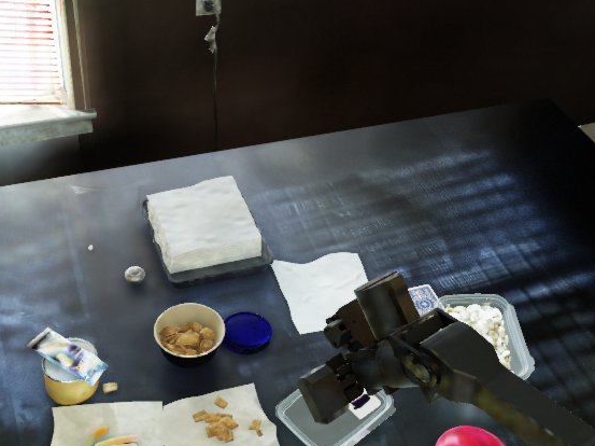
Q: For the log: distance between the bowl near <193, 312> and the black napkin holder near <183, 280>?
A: 0.3 ft
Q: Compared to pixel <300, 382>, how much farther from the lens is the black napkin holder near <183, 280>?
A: 1.6 ft
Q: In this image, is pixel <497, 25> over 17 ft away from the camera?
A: No
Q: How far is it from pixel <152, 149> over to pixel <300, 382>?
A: 5.0 ft
